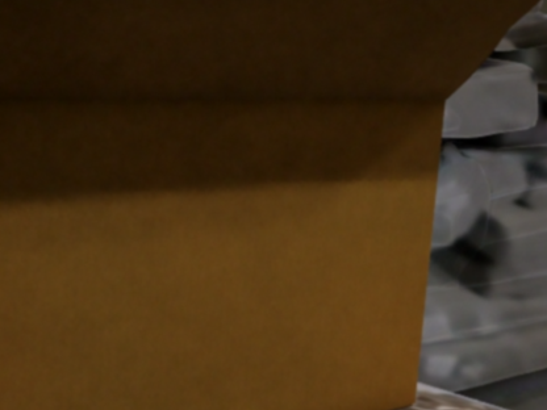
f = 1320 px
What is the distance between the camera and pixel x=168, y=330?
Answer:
~89.7 centimeters.
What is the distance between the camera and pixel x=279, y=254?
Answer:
~96.4 centimeters.
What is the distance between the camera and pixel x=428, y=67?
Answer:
~101.1 centimeters.
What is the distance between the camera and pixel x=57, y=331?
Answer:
~82.8 centimeters.
